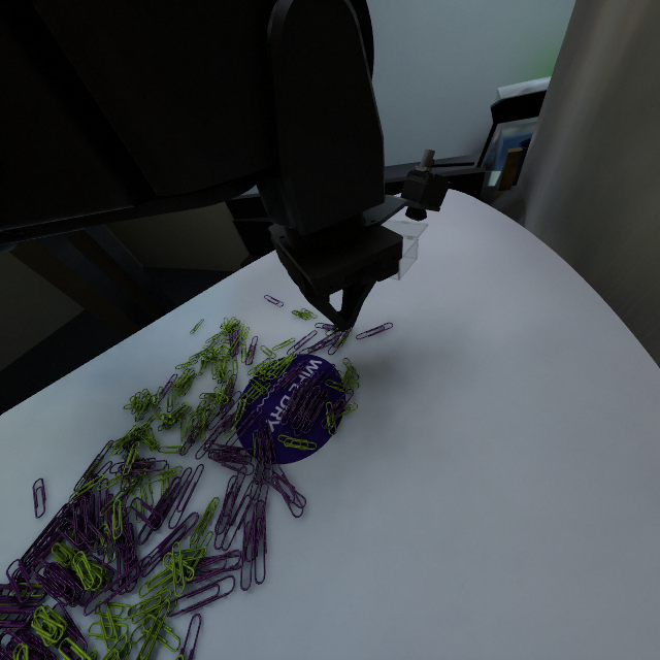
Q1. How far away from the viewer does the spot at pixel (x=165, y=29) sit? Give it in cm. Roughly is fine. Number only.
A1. 8

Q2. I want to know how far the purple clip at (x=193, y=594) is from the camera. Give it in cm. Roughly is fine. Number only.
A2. 17

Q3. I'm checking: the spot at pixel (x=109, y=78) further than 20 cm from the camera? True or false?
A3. False

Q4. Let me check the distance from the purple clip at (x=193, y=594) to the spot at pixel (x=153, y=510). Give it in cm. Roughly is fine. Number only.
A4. 7

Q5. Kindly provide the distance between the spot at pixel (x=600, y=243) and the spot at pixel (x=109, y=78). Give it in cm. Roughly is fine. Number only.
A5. 49

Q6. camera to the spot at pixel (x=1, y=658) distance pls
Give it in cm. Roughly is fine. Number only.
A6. 16

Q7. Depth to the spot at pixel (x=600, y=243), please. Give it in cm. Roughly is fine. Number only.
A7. 31

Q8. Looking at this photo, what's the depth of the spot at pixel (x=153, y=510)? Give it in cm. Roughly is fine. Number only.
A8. 20

